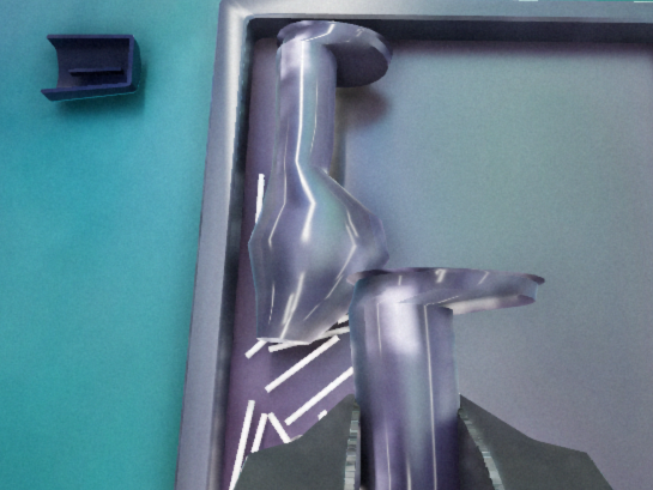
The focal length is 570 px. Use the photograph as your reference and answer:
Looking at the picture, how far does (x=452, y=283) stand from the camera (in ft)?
0.28

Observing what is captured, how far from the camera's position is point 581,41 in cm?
18.5

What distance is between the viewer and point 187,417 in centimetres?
15.2

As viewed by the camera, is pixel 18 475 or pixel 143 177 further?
pixel 143 177

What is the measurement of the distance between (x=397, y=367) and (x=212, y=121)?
0.378 ft

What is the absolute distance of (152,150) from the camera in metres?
0.19

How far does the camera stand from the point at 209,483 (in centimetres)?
14.7

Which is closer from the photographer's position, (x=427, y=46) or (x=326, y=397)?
(x=326, y=397)

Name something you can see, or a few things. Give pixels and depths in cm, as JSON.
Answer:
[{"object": "small dark cap", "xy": [89, 70], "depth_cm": 19.3}]

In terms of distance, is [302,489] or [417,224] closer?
[302,489]

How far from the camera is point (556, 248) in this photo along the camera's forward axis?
167mm

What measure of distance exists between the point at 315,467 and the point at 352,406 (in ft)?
0.09

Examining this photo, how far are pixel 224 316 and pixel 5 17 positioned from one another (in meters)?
0.14

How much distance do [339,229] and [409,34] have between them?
82 mm

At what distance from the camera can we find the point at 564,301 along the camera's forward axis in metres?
0.16

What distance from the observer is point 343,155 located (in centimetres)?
18.1

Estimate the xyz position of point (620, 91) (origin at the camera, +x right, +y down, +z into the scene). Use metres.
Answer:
(0.095, -0.050, 0.179)

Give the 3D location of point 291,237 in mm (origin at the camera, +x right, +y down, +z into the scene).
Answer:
(-8, -2, 144)
